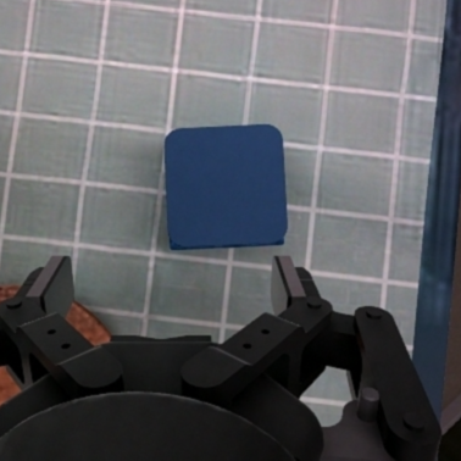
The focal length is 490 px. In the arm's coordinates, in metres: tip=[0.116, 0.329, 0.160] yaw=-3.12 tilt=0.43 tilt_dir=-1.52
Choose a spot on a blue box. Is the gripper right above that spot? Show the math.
Blue box: at (218, 179)
Where the gripper would land: (182, 263)
Error right in the image ≈ 0.021 m
Error up in the image ≈ 0.045 m
Image right, in the arm's axes = (cos(yaw), sin(yaw)) = (cos(-3.12), sin(-3.12)) = (-1.000, -0.022)
Image up, in the arm's axes = (-sin(yaw), cos(yaw)) = (0.022, -1.000)
Move = error right · image right + error up · image up = 0.021 · (-1.000, -0.022) + 0.045 · (0.022, -1.000) = (-0.020, -0.045) m
New position = tip + move = (0.116, 0.329) + (-0.020, -0.045) = (0.096, 0.284) m
Distance to move = √((-0.020)² + (-0.045)²) = 0.049 m
Lined up (within 0.02 m)? 0.049 ≥ 0.02, so no
